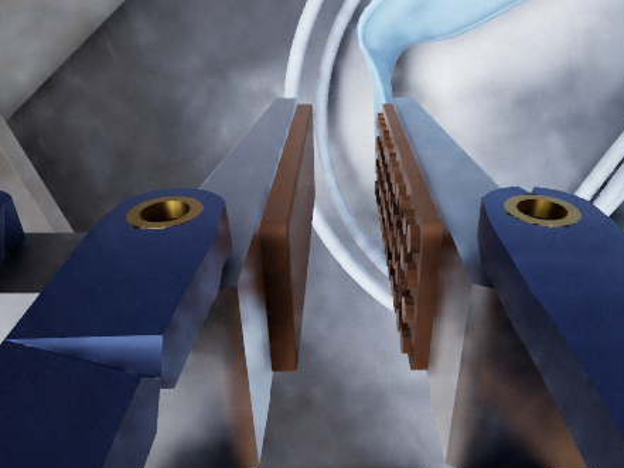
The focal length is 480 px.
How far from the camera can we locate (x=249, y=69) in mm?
240

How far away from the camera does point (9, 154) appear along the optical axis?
283mm

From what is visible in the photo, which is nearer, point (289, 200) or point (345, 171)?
point (289, 200)

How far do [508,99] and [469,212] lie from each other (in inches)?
6.69

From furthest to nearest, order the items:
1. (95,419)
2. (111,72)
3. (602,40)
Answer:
1. (111,72)
2. (602,40)
3. (95,419)

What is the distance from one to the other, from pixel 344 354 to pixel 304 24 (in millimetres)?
176

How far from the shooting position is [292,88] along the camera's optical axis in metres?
0.187

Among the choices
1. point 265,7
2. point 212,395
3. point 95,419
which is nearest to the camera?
point 95,419

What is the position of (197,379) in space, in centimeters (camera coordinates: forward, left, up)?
(4.3, 1.0, -1.3)

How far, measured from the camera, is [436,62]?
0.667ft

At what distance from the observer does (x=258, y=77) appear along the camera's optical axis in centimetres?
24.0

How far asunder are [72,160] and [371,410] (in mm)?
239

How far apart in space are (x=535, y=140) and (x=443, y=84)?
0.046 meters

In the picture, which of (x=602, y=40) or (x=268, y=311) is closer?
(x=268, y=311)

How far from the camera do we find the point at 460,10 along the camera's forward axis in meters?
0.172

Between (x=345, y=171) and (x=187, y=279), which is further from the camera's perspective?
(x=345, y=171)

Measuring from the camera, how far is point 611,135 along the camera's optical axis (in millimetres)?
185

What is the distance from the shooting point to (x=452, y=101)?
8.10 inches

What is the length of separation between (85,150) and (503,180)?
24.4 centimetres

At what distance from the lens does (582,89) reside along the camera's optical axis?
0.184m

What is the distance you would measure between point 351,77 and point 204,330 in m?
0.199

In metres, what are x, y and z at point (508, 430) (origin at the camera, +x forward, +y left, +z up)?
(0.044, -0.018, -0.018)

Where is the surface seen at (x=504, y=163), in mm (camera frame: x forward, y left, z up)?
(205, -84, 31)
